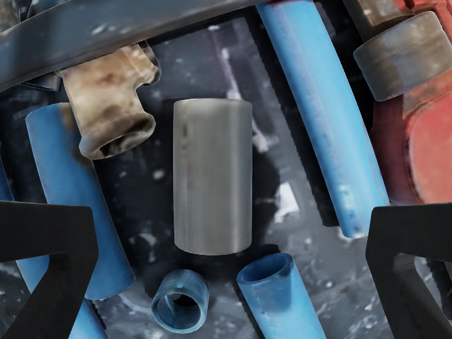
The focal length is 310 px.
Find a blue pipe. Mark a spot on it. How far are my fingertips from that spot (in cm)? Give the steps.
Where the fingertips would meet: at (231, 238), depth ≈ 7.2 cm
Blue pipe: at (309, 44), depth ≈ 9.9 cm
Ahead = object depth - fingertip depth = 9.9 - 7.2 = 2.7 cm
Right of the fingertips ≈ 2.6 cm
Down from the fingertips ≈ -5.4 cm
Total distance = sqrt(ahead^2 + right^2 + down^2) = sqrt(2.7^2 + 2.6^2 + (-5.4)^2) = 6.6 cm
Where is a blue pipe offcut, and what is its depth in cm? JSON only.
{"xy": [280, 325], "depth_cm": 9.4}
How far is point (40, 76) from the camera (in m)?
0.100
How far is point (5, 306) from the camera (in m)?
0.113
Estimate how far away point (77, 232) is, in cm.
6.2
